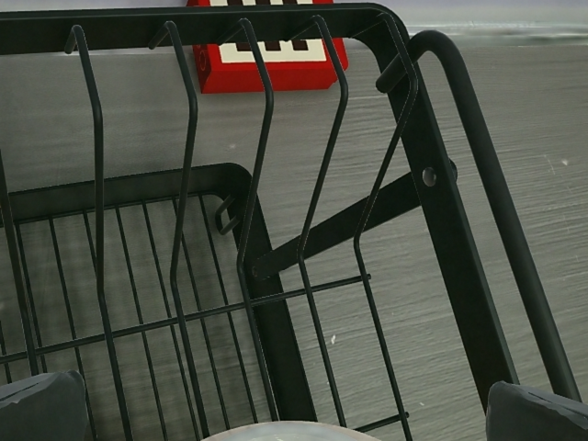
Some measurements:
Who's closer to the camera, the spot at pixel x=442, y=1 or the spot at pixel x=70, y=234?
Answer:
Pretty sure it's the spot at pixel x=70, y=234.
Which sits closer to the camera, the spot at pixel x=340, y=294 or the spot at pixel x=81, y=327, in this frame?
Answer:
The spot at pixel x=81, y=327 is nearer the lens.
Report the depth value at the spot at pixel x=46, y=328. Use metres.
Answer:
Estimated at 0.38 m.
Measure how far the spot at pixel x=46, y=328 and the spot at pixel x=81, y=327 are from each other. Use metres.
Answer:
About 0.02 m.
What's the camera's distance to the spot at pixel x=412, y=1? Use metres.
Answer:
0.53 m.
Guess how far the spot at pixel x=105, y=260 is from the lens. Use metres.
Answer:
Around 0.40 m.
